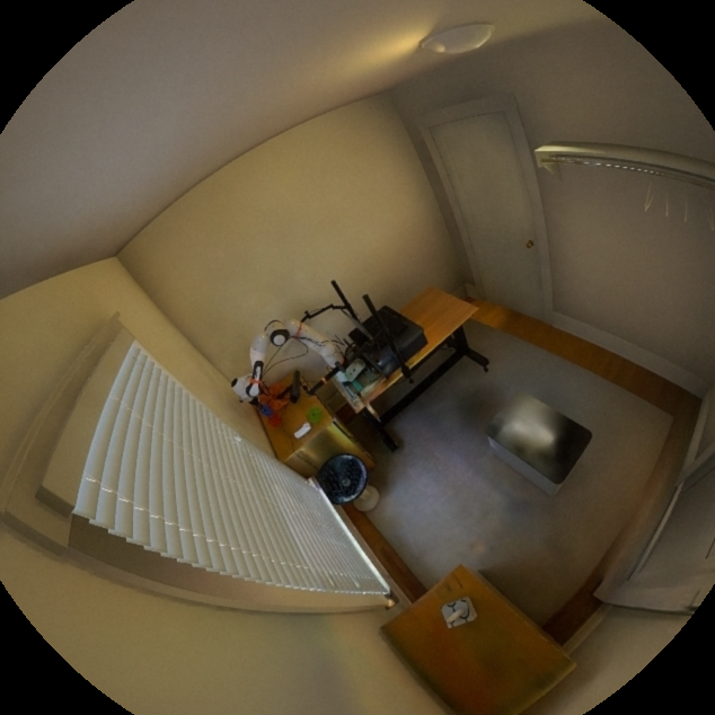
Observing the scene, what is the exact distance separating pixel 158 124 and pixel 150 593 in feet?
3.584

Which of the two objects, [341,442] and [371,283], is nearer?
[341,442]

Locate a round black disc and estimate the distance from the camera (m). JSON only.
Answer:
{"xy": [345, 482], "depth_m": 1.951}

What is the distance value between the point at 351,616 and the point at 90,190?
1.752 m

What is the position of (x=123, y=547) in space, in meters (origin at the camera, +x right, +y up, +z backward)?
(-0.472, -0.382, -0.359)

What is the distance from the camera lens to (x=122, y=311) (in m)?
1.184

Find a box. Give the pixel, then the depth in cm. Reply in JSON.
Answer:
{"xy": [530, 475], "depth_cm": 159.8}

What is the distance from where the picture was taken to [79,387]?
538mm

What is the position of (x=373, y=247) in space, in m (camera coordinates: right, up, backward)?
(0.148, 0.998, -2.511)

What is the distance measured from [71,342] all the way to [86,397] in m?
0.367

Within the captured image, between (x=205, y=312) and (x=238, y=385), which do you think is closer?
(x=238, y=385)

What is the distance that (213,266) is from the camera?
1.922 m

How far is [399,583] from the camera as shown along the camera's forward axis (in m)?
1.593

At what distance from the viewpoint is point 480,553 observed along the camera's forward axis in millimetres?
1507

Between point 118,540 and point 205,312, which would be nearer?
point 118,540

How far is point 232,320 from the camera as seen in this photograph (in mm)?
2168

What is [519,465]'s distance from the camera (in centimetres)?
165.5

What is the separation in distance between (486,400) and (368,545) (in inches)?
60.22

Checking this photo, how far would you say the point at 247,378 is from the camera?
181.0 centimetres
